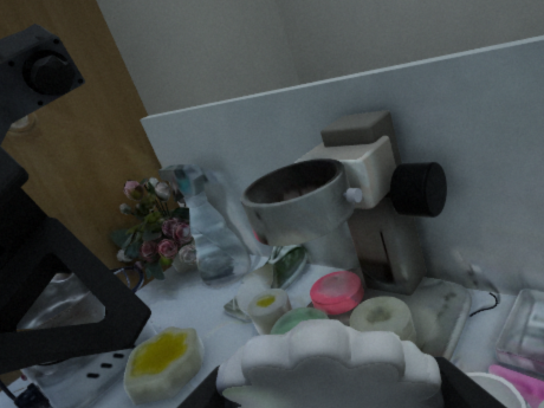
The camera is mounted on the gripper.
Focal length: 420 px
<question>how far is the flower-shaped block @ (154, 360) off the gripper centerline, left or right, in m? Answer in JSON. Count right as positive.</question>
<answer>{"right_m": -0.178}</answer>
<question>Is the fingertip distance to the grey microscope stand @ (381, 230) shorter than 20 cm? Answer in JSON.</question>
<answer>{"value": false}</answer>
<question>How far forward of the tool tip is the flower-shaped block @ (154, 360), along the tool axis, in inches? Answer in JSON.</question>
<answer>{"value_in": 11.6}</answer>
